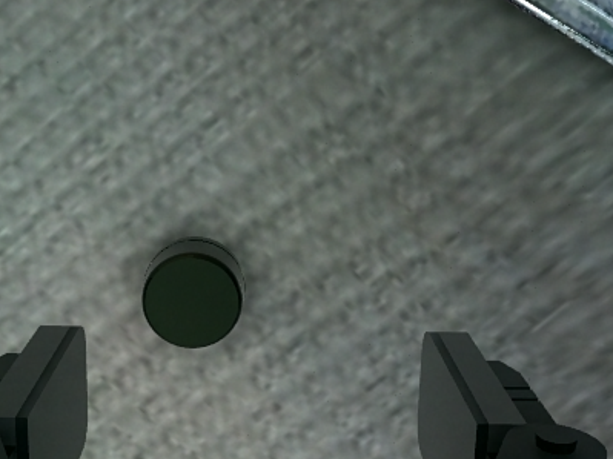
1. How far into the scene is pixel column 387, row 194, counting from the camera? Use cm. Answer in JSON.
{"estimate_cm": 28.3}
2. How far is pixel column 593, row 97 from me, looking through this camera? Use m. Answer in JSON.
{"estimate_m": 0.280}
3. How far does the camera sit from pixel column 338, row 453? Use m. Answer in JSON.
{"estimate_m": 0.304}
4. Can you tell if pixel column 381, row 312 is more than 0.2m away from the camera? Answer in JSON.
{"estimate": true}
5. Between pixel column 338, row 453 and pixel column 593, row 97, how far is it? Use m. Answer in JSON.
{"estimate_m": 0.141}
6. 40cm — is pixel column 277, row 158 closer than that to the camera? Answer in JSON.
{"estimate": true}
